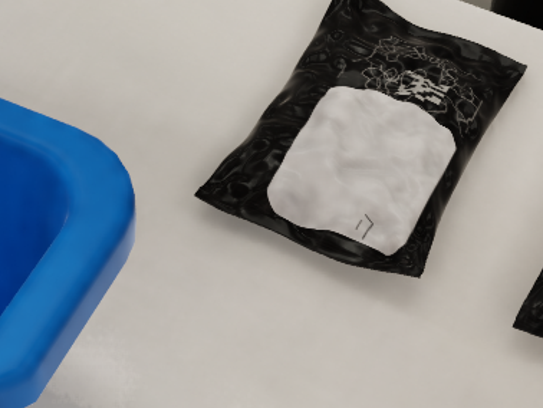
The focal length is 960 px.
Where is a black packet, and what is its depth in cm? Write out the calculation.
Pixel: (335, 188)
Endpoints: (280, 90), (458, 181)
Span in the image = √((458 − 280)² + (181 − 90)²) = 200 px
Physical span ≈ 7.2 cm
Depth = focal length × physical span / span in the image = 960 × 7.2 / 200 = 34.6 cm
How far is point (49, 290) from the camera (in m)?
0.214
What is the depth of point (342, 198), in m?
0.323
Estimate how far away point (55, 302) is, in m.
0.212
